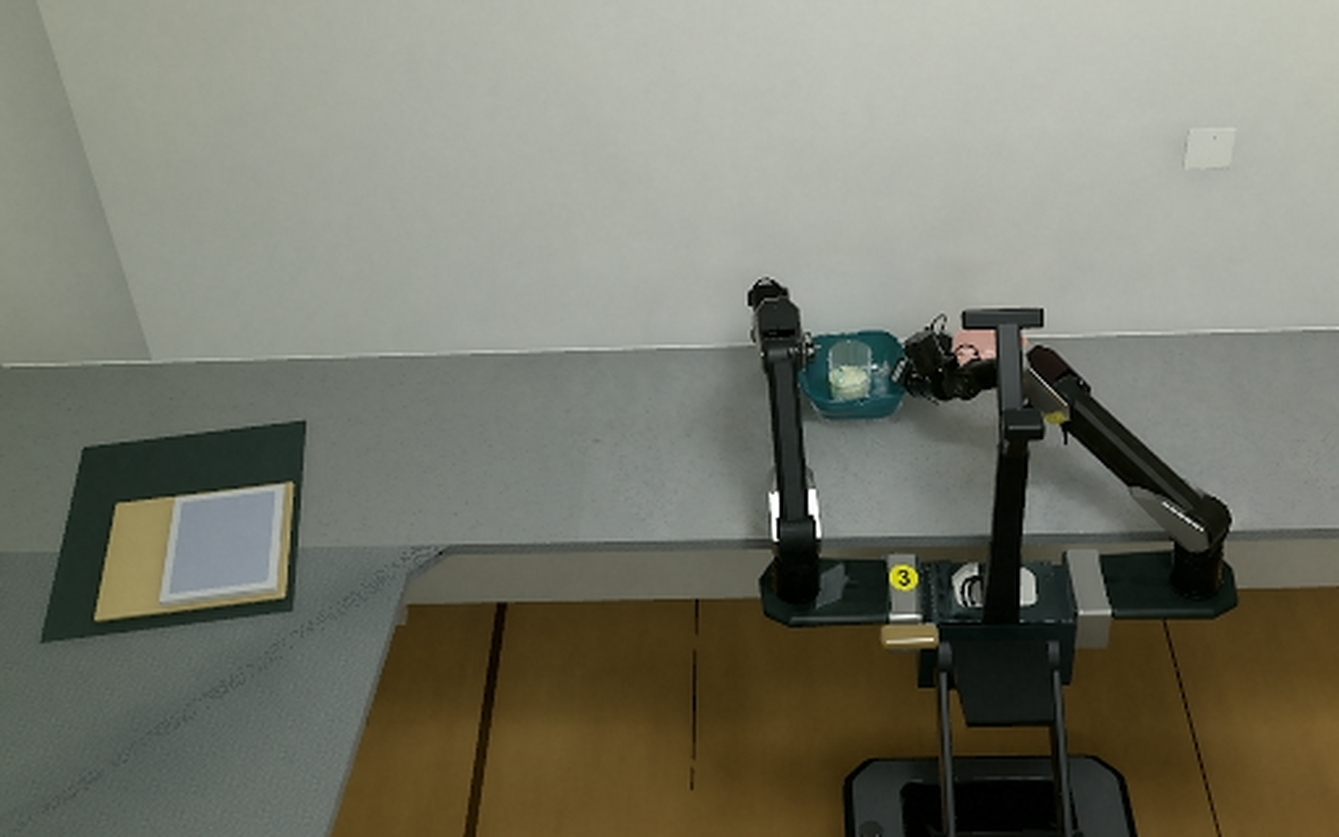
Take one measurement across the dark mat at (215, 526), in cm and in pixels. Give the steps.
Real size ~ 43.7 cm
Edge pixels: (60, 545), (300, 516)
Apparent size = sqrt((300 - 60)**2 + (545 - 516)**2) = 242 px
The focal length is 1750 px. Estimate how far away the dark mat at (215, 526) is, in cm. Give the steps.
Distance = focal length * real size / apparent size = 1750 * 43.7 / 242 = 316.0 cm
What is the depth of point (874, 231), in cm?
333.6
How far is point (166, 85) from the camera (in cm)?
318.4
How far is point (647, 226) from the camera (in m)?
3.346
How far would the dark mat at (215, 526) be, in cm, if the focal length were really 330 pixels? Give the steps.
Distance = focal length * real size / apparent size = 330 * 43.7 / 242 = 59.6 cm
